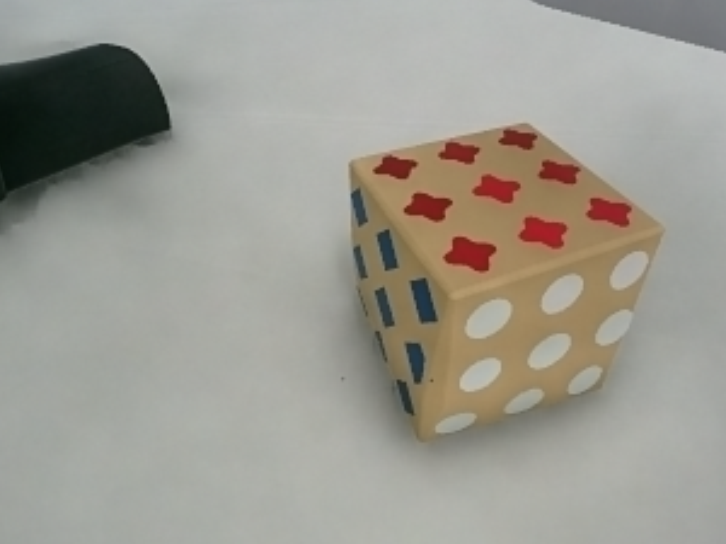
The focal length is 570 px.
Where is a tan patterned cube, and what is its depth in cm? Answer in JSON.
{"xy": [487, 322], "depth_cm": 11.8}
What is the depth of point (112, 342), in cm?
17.2
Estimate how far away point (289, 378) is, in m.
0.163
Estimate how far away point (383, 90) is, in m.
0.309
